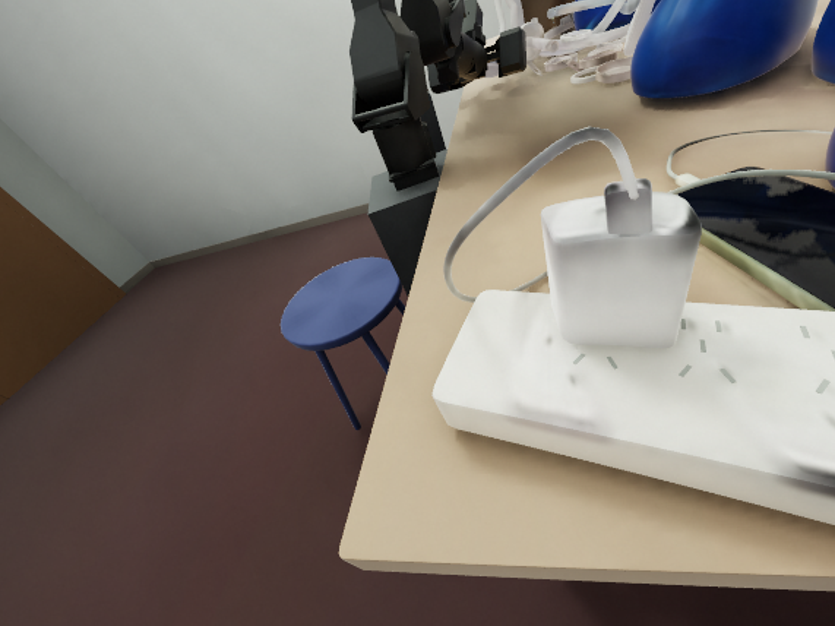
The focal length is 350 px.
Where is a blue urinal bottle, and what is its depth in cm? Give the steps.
Location: (704, 46)
Edge pixels: (642, 32), (808, 32)
Apparent span = 808 − 642 = 166 px
True span ≈ 16.9 cm
Distance = focal length × true span / apparent span = 350 × 16.9 / 166 = 35.6 cm
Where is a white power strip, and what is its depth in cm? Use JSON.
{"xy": [812, 449], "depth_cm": 11.2}
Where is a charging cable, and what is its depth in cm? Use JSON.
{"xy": [623, 205], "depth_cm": 11.8}
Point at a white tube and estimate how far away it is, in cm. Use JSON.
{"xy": [533, 44], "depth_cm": 68.6}
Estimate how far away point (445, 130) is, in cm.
202.1
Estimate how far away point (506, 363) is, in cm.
17.1
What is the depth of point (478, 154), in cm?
48.0
